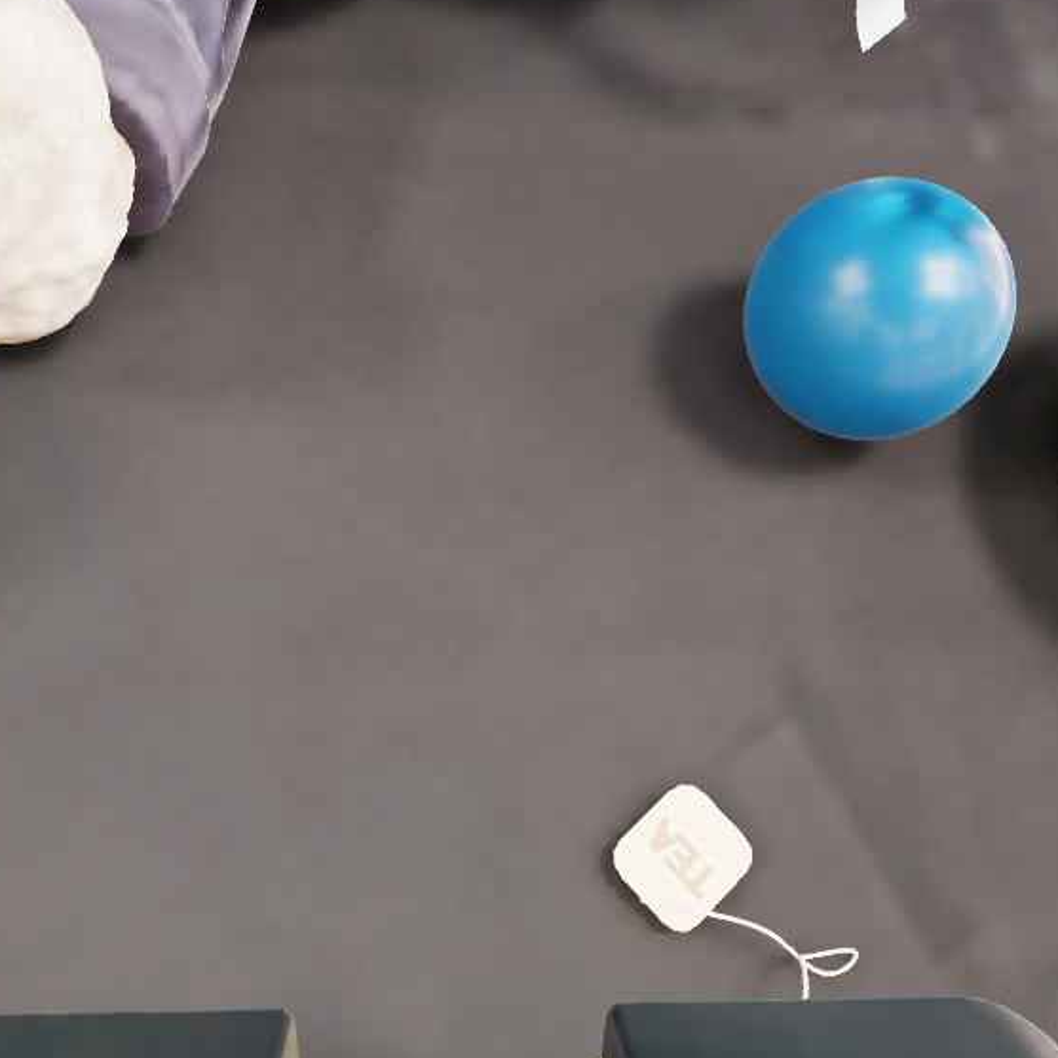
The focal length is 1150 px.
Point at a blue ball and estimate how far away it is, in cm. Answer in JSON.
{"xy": [912, 331], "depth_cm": 25.6}
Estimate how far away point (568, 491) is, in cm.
29.2
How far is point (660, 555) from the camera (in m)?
0.29
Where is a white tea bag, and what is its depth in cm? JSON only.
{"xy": [688, 834], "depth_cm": 26.2}
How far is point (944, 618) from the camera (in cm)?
29.4
